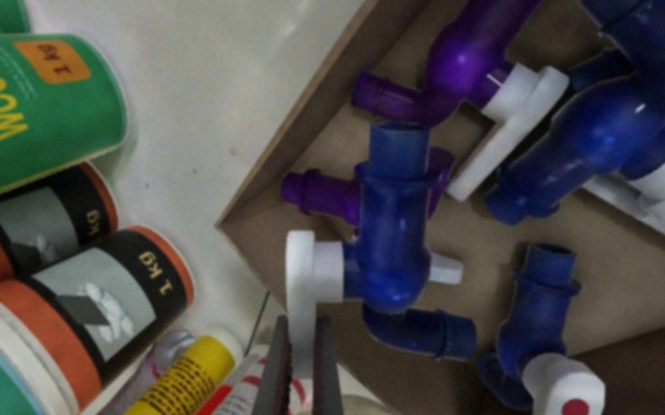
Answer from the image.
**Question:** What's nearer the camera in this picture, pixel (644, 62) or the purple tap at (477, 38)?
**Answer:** Pixel (644, 62).

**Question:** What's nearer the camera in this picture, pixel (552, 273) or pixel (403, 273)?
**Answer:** Pixel (403, 273).

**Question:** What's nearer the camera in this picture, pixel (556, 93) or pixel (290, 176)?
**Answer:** Pixel (556, 93).

